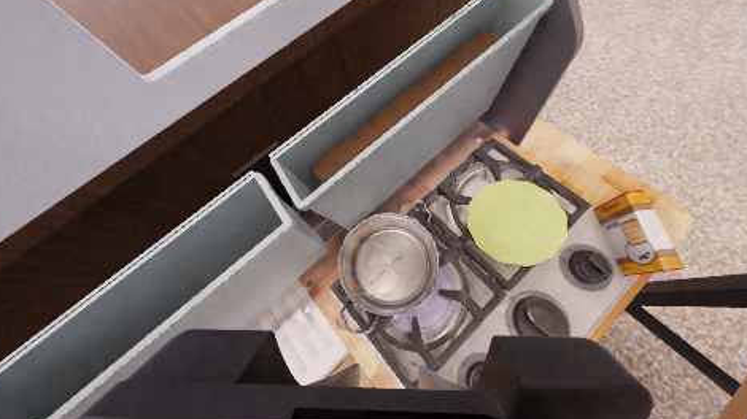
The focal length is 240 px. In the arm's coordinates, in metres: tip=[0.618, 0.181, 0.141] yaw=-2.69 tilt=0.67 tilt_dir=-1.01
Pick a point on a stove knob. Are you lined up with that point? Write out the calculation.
Stove knob: pixel (585, 273)
Where the gripper would land if it went straight down: (399, 342)
Error right in the image ≈ 0.186 m
Error up in the image ≈ 0.067 m
Image right, in the arm's axes = (cos(yaw), sin(yaw)) = (cos(-2.69), sin(-2.69)) = (-0.900, -0.436)
Image up, in the arm's axes = (-sin(yaw), cos(yaw)) = (0.436, -0.900)
Move = error right * image right + error up * image up = 0.186 * (-0.900, -0.436) + 0.067 * (0.436, -0.900) = (-0.138, -0.141) m
Target = tip + move = (0.618, 0.181) + (-0.138, -0.141) = (0.480, 0.040) m
Distance to move = sqrt((-0.138)^2 + (-0.141)^2) = 0.197 m
Lined up (within 0.02 m)? 0.197 >= 0.02, so no
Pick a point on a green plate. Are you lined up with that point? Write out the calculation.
Green plate: pixel (530, 227)
Where the gripper would land if it went straight down: (399, 342)
Error right in the image ≈ 0.139 m
Error up in the image ≈ 0.113 m
Image right, in the arm's axes = (cos(yaw), sin(yaw)) = (cos(-2.69), sin(-2.69)) = (-0.900, -0.436)
Image up, in the arm's axes = (-sin(yaw), cos(yaw)) = (0.436, -0.900)
Move = error right * image right + error up * image up = 0.139 * (-0.900, -0.436) + 0.113 * (0.436, -0.900) = (-0.076, -0.162) m
Target = tip + move = (0.618, 0.181) + (-0.076, -0.162) = (0.542, 0.019) m
Distance to move = sqrt((-0.076)^2 + (-0.162)^2) = 0.179 m
Lined up (within 0.02 m)? 0.179 >= 0.02, so no
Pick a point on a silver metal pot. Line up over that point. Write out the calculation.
Silver metal pot: pixel (382, 254)
Where the gripper would land if it went straight down: (399, 342)
Error right in the image ≈ -0.017 m
Error up in the image ≈ 0.086 m
Image right, in the arm's axes = (cos(yaw), sin(yaw)) = (cos(-2.69), sin(-2.69)) = (-0.900, -0.436)
Image up, in the arm's axes = (-sin(yaw), cos(yaw)) = (0.436, -0.900)
Move = error right * image right + error up * image up = -0.017 * (-0.900, -0.436) + 0.086 * (0.436, -0.900) = (0.053, -0.070) m
Target = tip + move = (0.618, 0.181) + (0.053, -0.070) = (0.671, 0.111) m
Distance to move = sqrt(0.053^2 + (-0.070)^2) = 0.088 m
Lined up already (within 0.02 m)? 0.088 >= 0.02, so no
